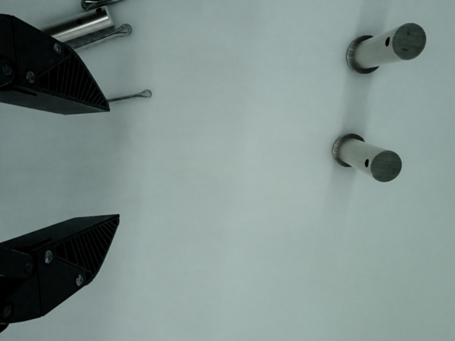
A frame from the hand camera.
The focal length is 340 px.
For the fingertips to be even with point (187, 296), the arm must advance 99 millimeters.
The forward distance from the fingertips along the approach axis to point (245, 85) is 75 millimeters.
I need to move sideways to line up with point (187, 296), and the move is 28 millimeters right.
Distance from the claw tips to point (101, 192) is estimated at 88 millimeters.
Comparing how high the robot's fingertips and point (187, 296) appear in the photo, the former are higher.
